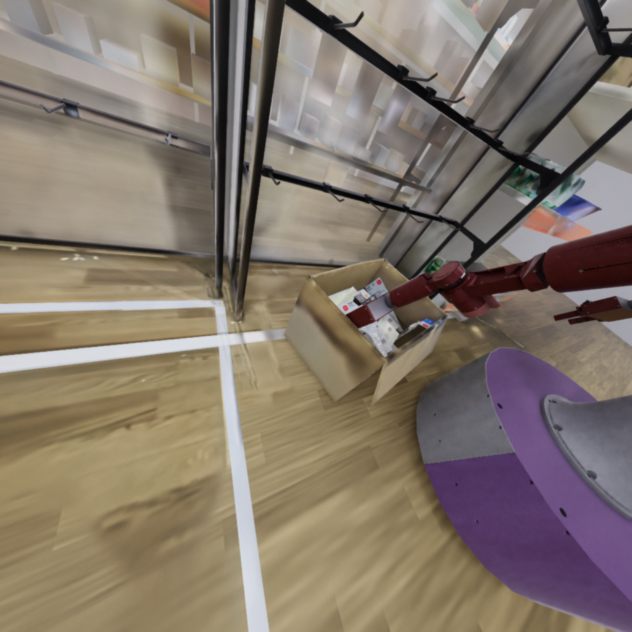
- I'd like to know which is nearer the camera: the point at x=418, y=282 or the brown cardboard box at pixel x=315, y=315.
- Checking the point at x=418, y=282 against the brown cardboard box at pixel x=315, y=315, the one with less depth is the point at x=418, y=282.
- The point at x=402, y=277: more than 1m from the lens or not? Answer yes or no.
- no
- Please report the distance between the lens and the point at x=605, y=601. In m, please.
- Along the camera's viewing axis, the point at x=605, y=601 is 0.331m out.
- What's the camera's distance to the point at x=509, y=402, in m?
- The distance between the lens and the point at x=509, y=402 is 0.493m.
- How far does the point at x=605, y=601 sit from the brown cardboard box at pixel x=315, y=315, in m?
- The brown cardboard box at pixel x=315, y=315 and the point at x=605, y=601 are 0.706m apart.
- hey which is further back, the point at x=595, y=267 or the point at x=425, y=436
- Of the point at x=595, y=267 and the point at x=425, y=436, the more distant from the viewpoint is the point at x=425, y=436.
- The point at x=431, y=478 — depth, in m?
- The estimated depth of the point at x=431, y=478 from the camera is 0.559m.
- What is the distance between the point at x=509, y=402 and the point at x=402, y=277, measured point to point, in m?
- From the point at x=509, y=402 to the point at x=402, y=277 it is 0.456m.
